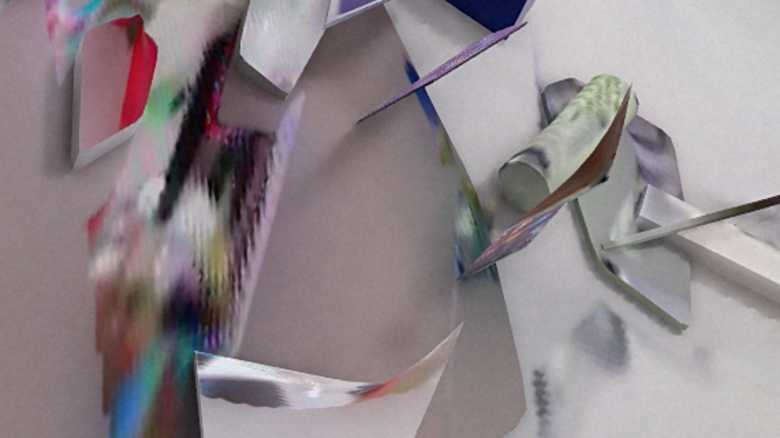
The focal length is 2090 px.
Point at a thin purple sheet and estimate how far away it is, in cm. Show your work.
Position in the image: (458, 60)
Opposite edges: (356, 123), (515, 24)
Size in the image = √((515 - 356)² + (123 - 24)²) = 187 px
Actual size ≈ 16.2 cm
Depth = focal length · actual size / size in the image = 2090 · 16.2 / 187 = 181.1 cm
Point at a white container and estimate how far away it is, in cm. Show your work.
Position in the image: (272, 425)
Opposite edges: (199, 417), (434, 390)
Size in the image = √((434 - 199)² + (417 - 390)²) = 237 px
Actual size ≈ 17.2 cm
Depth = focal length · actual size / size in the image = 2090 · 17.2 / 237 = 151.7 cm
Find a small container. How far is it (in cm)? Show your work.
Position in the image: (103, 113)
Opposite edges: (73, 90), (148, 93)
Size in the image = √((148 - 73)² + (93 - 90)²) = 75 px
Actual size ≈ 6.1 cm
Depth = focal length · actual size / size in the image = 2090 · 6.1 / 75 = 170.0 cm
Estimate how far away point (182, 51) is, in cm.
177.6
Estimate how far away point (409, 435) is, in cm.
144.9
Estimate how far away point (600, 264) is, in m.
1.82
